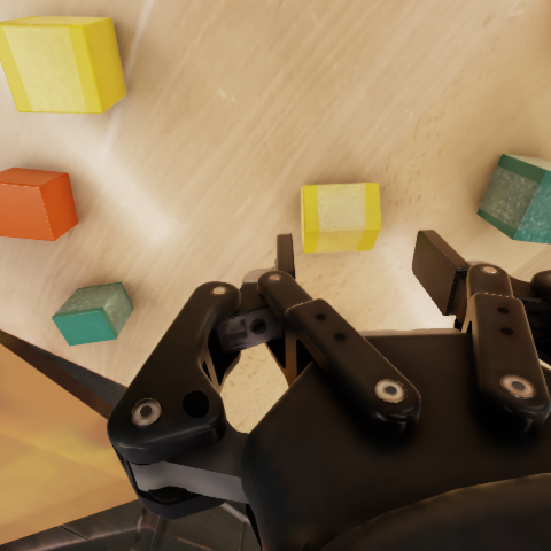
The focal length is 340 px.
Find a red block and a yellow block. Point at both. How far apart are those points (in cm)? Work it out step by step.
Red block: pixel (6, 191), depth ≈ 17.7 cm
Yellow block: pixel (41, 53), depth ≈ 14.4 cm
Gap in the image plane ≈ 6.5 cm
Depth gap = 17.7 - 14.4 = 3.3 cm
Distance = √(gap in the image plane² + depth gap²) = √(6.5² + 3.3²) = 7.3 cm
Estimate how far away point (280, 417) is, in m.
0.071
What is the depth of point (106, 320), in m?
0.214
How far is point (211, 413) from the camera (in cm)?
6.7
